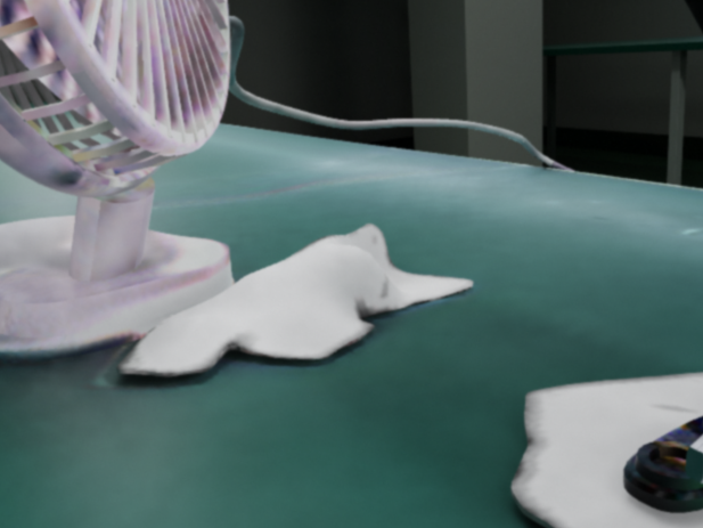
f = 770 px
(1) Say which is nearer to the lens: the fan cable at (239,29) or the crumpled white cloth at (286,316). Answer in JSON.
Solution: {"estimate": "crumpled white cloth"}
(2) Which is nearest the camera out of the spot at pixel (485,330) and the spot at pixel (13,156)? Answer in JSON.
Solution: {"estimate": "spot at pixel (13,156)"}
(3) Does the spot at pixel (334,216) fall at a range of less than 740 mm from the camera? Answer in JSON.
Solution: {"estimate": true}
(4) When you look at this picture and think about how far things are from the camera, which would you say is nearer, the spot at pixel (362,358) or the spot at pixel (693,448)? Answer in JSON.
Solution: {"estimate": "spot at pixel (693,448)"}
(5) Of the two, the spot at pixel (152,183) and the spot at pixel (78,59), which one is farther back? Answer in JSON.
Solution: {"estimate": "spot at pixel (152,183)"}
